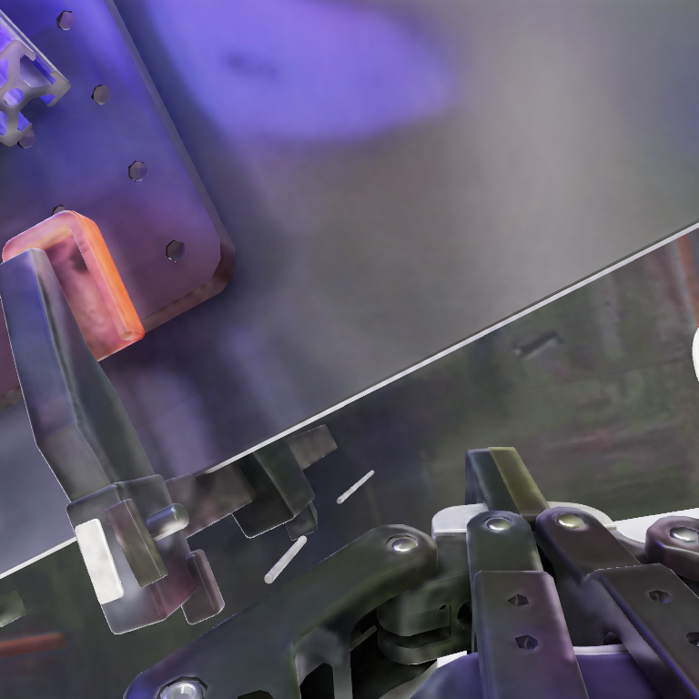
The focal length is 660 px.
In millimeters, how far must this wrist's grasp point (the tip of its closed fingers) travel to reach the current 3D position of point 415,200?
79

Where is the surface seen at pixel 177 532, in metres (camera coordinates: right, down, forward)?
(-0.042, 0.045, 0.163)

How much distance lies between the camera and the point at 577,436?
3.042 ft

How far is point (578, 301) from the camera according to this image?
3.085ft

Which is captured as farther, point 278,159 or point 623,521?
point 623,521

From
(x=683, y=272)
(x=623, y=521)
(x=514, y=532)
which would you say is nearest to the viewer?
(x=514, y=532)

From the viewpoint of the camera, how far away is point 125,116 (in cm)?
18.5

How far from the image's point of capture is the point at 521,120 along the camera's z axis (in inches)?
7.13

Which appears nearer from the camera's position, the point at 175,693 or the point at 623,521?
the point at 175,693

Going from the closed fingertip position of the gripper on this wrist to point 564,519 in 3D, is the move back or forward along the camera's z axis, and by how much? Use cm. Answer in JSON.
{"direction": "back", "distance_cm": 4.7}

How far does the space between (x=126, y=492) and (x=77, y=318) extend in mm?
55

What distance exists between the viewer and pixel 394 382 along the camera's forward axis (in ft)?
3.183

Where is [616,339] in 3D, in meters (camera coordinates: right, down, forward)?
(0.374, -0.015, 0.929)

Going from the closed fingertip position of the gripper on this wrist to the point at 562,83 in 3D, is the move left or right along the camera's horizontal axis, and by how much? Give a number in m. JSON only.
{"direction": "right", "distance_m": 0.022}

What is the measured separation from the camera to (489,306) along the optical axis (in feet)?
0.587

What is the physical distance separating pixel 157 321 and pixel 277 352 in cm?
3.5

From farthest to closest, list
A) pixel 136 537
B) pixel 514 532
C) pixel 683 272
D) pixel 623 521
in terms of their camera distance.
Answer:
pixel 683 272 → pixel 623 521 → pixel 136 537 → pixel 514 532

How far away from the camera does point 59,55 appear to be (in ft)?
0.621

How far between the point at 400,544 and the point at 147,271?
0.106 m

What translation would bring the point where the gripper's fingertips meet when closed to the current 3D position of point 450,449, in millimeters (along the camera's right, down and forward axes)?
(109, 109, 782)

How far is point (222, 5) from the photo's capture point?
197 millimetres

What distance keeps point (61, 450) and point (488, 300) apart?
112 millimetres

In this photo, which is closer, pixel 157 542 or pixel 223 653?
pixel 223 653

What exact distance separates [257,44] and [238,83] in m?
0.013

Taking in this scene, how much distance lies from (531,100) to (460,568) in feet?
0.418

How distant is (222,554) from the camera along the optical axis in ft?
3.244

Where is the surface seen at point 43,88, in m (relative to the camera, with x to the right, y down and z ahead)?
(-0.084, -0.071, 0.181)
